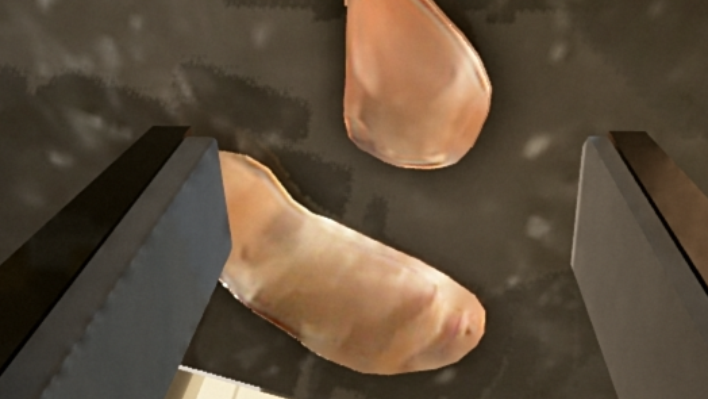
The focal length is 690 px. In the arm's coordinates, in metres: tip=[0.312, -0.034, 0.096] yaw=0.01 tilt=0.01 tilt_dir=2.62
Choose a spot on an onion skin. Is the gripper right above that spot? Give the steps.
Onion skin: pixel (433, 112)
Spot straight below the gripper: (409, 73)
Error right in the image ≈ 0.004 m
Error up in the image ≈ -0.007 m
Image right, in the arm's axes = (cos(yaw), sin(yaw)) = (cos(0.01), sin(0.01)) = (1.000, 0.010)
Image up, in the arm's axes = (-sin(yaw), cos(yaw)) = (-0.010, 1.000)
Move = error right * image right + error up * image up = 0.004 * (1.000, 0.010) + (-0.007) * (-0.010, 1.000) = (0.004, -0.007) m
Goal = tip + move = (0.312, -0.034) + (0.004, -0.007) = (0.316, -0.041) m
Distance to move = sqrt(0.004^2 + (-0.007)^2) = 0.008 m
Lined up (within 0.02 m)? 0.008 < 0.02, so yes
